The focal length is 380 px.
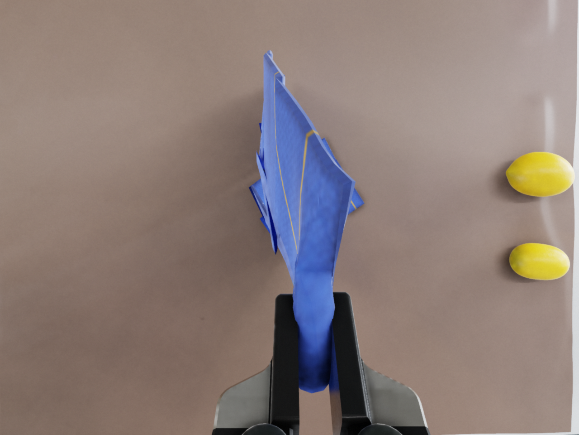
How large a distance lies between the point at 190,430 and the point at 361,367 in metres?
0.631

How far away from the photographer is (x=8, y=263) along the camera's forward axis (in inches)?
23.37

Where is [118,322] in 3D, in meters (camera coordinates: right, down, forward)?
(-0.269, 0.165, 0.604)

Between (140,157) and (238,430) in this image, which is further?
(140,157)

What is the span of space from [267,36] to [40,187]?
1.374 ft

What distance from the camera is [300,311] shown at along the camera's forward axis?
0.337 ft

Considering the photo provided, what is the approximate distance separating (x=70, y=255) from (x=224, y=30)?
42.0 cm

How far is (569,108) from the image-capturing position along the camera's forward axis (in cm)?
61.5

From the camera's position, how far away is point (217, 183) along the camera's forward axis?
1.968 feet

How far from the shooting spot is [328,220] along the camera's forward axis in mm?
104

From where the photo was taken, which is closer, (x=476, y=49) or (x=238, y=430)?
(x=238, y=430)

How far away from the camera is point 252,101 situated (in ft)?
1.955

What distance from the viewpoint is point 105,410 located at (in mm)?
610

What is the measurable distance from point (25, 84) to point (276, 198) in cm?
58.1

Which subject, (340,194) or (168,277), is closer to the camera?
(340,194)

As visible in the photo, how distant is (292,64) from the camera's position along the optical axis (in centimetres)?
59.6

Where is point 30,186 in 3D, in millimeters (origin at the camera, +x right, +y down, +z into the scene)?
(-398, -48, 590)
